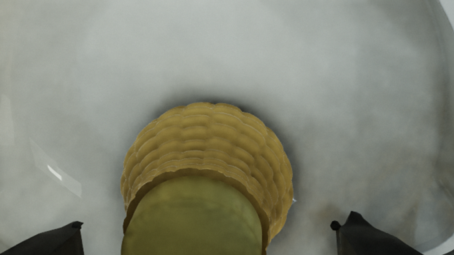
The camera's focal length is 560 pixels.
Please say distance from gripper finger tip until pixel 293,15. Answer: around 4.8 centimeters
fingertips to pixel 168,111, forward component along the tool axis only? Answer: around 2.1 centimeters
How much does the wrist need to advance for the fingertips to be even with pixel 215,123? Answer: around 1.4 centimeters
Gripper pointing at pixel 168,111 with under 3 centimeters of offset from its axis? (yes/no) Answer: yes
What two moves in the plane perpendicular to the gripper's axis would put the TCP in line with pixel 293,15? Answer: right: 1.7 centimeters and up: 3.8 centimeters
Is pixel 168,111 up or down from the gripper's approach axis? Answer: up
